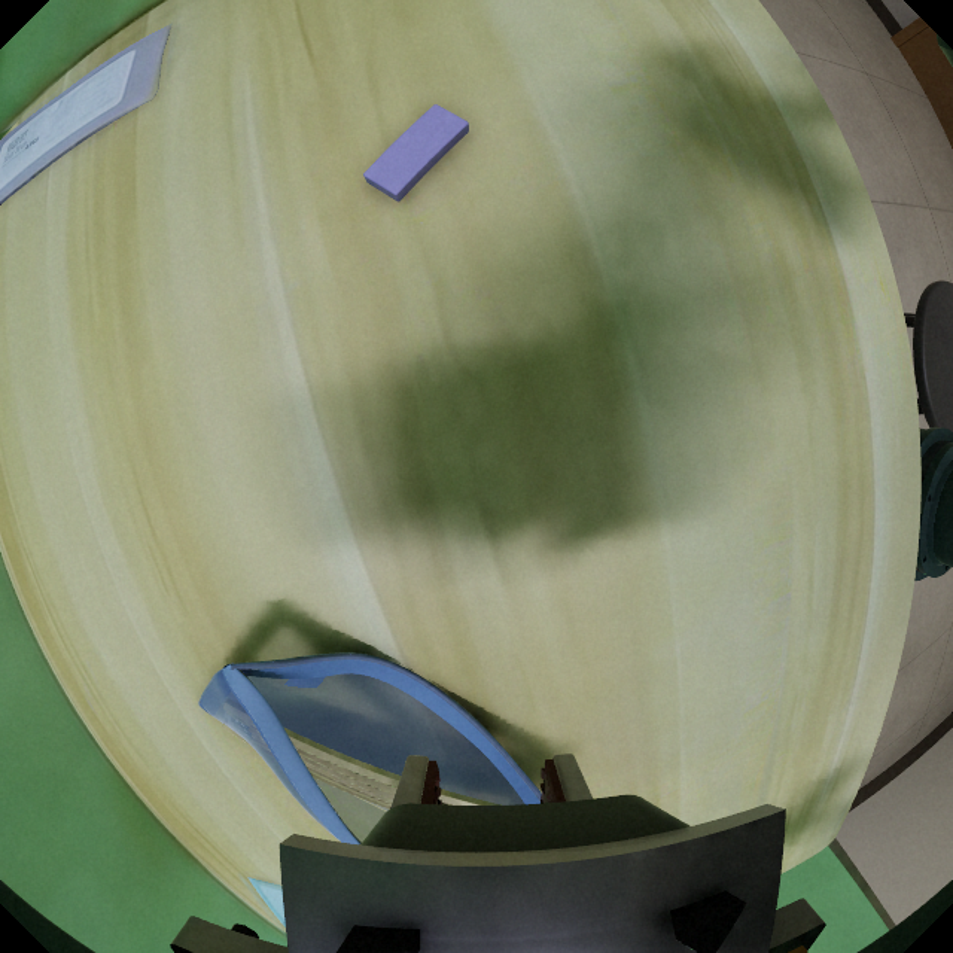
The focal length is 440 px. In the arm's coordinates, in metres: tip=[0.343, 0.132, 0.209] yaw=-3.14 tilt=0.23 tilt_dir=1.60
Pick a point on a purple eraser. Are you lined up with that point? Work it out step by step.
Purple eraser: pixel (396, 169)
Going straight down, the gripper lands at: (482, 595)
Error right in the image ≈ -0.040 m
Error up in the image ≈ 0.201 m
Image right, in the arm's axes = (cos(yaw), sin(yaw)) = (cos(-3.14), sin(-3.14)) = (-1.000, -0.002)
Image up, in the arm's axes = (-sin(yaw), cos(yaw)) = (0.002, -1.000)
Move = error right × image right + error up × image up = -0.040 × (-1.000, -0.002) + 0.201 × (0.002, -1.000) = (0.040, -0.201) m
Goal = tip + move = (0.343, 0.132) + (0.040, -0.201) = (0.383, -0.069) m
Length of the move = √(0.040² + (-0.201)²) = 0.205 m
Lined up (within 0.02 m)? 0.205 ≥ 0.02, so no
